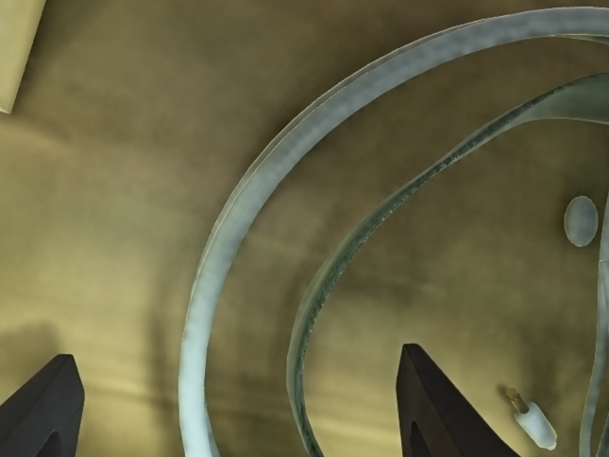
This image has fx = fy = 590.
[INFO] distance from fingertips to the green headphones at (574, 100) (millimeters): 99
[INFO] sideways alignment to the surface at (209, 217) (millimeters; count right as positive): -10
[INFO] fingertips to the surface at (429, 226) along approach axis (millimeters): 61
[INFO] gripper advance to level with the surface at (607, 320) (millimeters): 35
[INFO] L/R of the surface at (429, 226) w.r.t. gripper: right
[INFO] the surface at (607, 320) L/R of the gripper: right
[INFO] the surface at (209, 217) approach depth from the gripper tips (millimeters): 48
